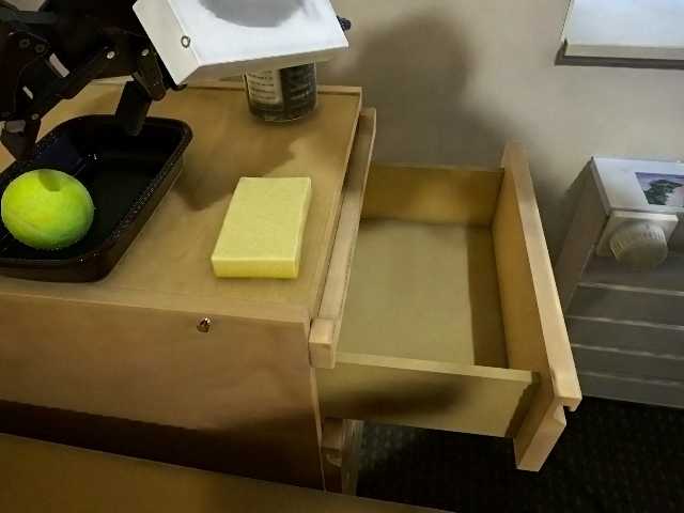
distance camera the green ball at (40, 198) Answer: 0.384 m
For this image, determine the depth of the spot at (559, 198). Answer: 0.802 m
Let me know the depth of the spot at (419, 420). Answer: 0.496 m
